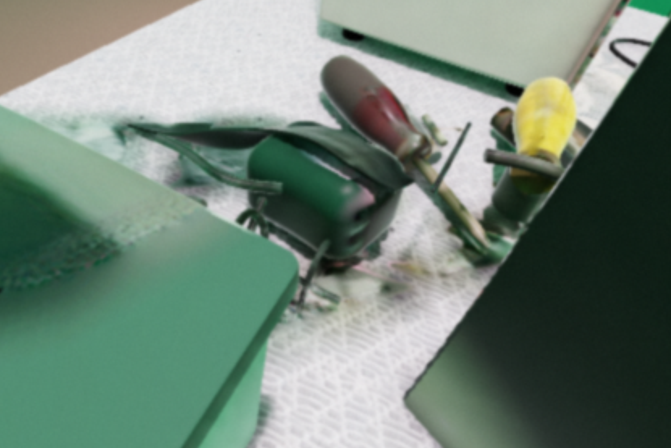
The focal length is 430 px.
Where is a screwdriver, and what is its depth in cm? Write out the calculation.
Location: (398, 138)
Opposite edges: (365, 138), (400, 102)
Size in pixels = √((400 - 365)² + (138 - 102)²) = 50 px
Real size ≈ 2.5 cm
Distance from the camera = focal length · real size / size in pixels = 430 · 2.5 / 50 = 21.5 cm
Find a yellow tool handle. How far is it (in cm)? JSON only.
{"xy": [544, 107], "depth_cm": 19.7}
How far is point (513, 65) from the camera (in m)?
0.266
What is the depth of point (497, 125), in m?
0.247
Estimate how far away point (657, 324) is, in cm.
6.5
